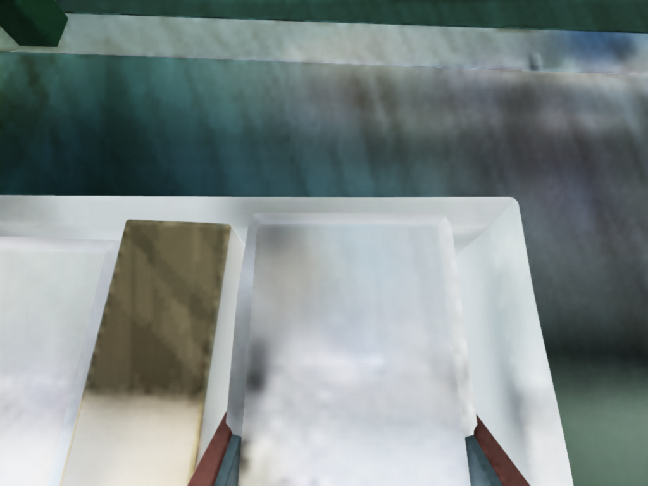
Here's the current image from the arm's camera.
Kindly provide the distance between the packet @ (x=336, y=335) and pixel (x=436, y=355). (Unit: millimeters)
33 mm
Depth to the packet @ (x=336, y=335), please. (Unit: millimeters)
113 mm
Pixel (x=169, y=206) — depth in millimeters?
151 mm
If I'm looking through this camera, how far away is pixel (x=179, y=180) in millimeters?
278 mm
Would you say pixel (x=279, y=308) sits under 60 mm away from the camera? (Y/N)
N
How far does pixel (x=436, y=355) lie from the point of view of this shot in millimeters?
111 mm
